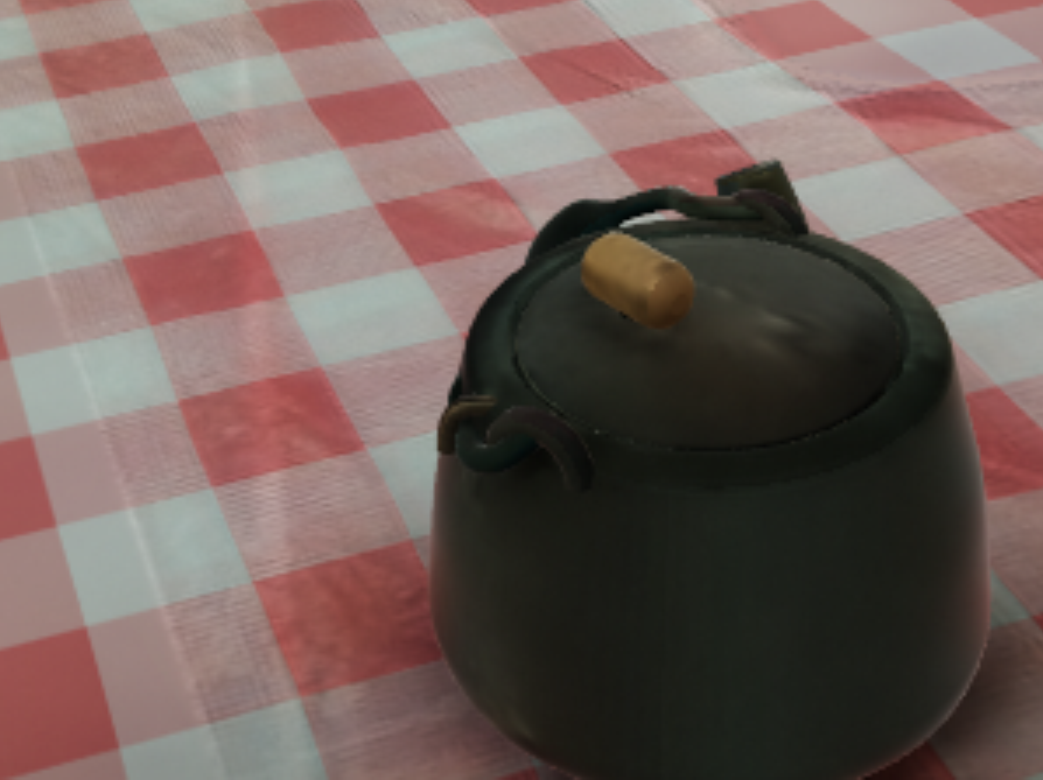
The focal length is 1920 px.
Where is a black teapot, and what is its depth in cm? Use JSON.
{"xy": [537, 592], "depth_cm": 28.6}
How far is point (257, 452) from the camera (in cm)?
37.7
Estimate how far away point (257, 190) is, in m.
0.467
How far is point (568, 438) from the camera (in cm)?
27.3
